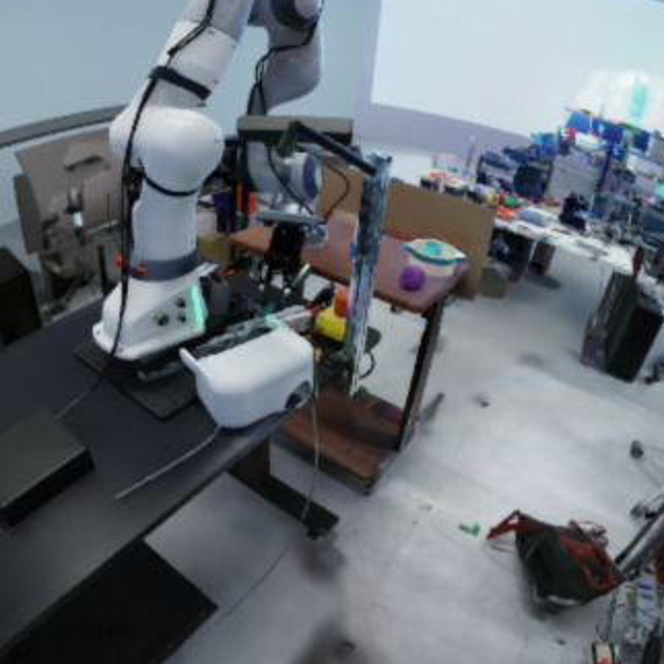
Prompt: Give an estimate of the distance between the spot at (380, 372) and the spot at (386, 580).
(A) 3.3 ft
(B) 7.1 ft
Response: A

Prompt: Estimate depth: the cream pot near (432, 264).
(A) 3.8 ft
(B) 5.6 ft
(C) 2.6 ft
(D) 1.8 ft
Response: A

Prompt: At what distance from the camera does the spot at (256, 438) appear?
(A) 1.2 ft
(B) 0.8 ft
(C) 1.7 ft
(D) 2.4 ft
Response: D

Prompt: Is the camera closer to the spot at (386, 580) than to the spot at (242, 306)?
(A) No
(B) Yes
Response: A

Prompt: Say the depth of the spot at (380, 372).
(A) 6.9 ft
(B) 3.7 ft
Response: A

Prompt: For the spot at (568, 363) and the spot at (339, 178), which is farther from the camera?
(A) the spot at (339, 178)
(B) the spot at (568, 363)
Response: B

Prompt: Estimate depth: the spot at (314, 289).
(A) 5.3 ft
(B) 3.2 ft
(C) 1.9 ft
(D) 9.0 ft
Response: D

